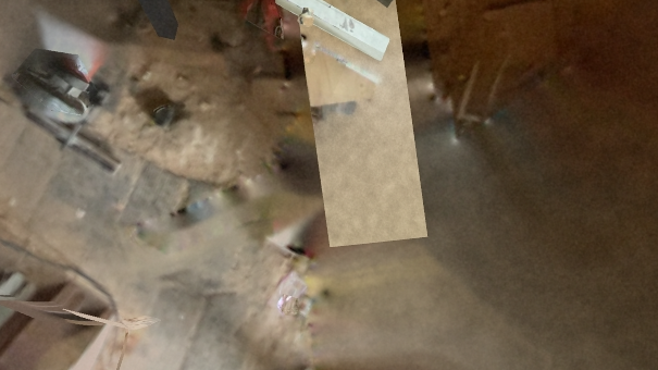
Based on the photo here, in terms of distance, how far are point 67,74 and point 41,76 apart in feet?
0.24

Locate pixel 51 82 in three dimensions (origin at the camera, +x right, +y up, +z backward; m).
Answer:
(-0.834, 0.309, -2.461)

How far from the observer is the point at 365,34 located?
1794 mm

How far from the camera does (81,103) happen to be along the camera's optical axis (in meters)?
2.50

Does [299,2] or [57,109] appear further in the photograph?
[57,109]

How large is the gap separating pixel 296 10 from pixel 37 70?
40.60 inches

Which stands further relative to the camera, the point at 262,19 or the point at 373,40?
the point at 262,19

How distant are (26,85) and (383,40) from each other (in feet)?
4.03

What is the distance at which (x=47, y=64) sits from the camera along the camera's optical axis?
246.4cm

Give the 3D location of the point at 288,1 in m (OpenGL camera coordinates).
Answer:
(-0.089, 0.404, -1.784)

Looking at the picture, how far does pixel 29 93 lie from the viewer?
2.48 metres

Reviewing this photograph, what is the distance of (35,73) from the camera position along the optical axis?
8.050ft

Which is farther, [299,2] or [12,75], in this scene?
[12,75]

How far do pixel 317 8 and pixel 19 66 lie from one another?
44.77 inches

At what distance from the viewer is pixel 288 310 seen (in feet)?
8.17

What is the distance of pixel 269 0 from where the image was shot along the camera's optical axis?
2.53 meters

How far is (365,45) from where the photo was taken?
1.80m
